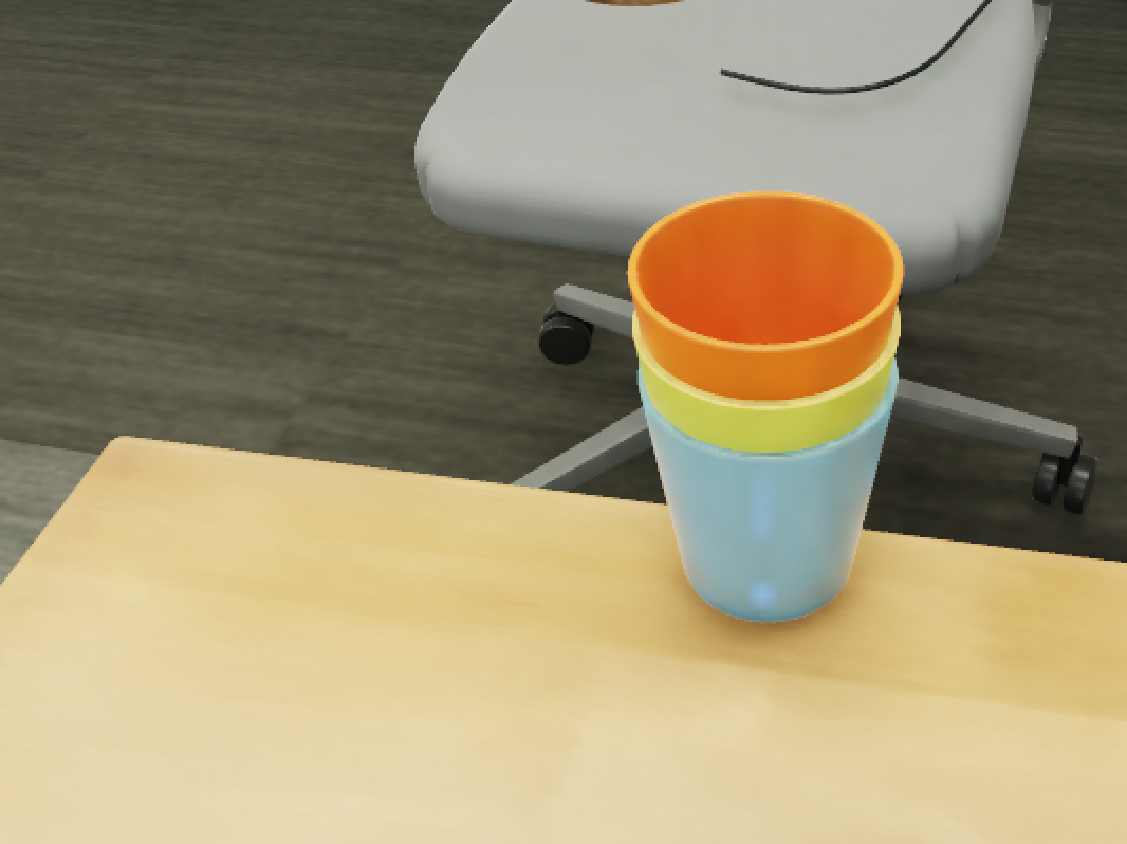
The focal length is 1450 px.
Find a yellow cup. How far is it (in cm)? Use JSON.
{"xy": [838, 405], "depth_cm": 39.8}
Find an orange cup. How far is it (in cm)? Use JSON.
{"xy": [813, 263], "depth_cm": 44.4}
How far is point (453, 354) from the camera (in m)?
1.79
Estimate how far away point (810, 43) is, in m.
1.20
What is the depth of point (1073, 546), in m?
1.51
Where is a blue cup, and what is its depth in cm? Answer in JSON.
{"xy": [749, 515], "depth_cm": 42.4}
